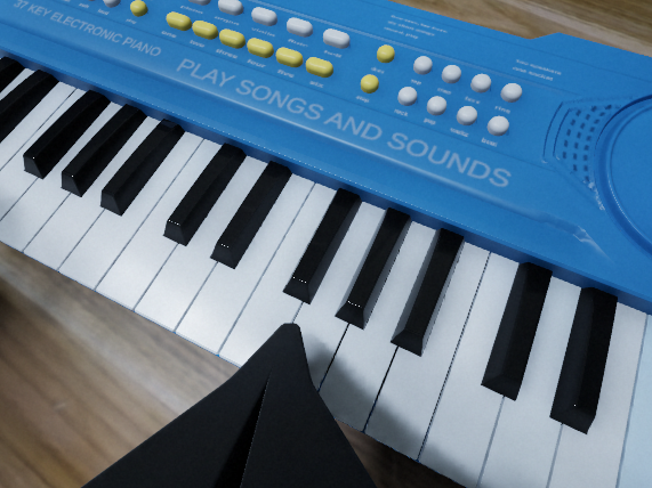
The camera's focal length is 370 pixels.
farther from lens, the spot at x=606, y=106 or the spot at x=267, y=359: the spot at x=606, y=106
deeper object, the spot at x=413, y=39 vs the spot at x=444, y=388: the spot at x=413, y=39
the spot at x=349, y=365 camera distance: 4.3 in
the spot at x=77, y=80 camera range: 6.0 in
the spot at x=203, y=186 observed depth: 5.1 in
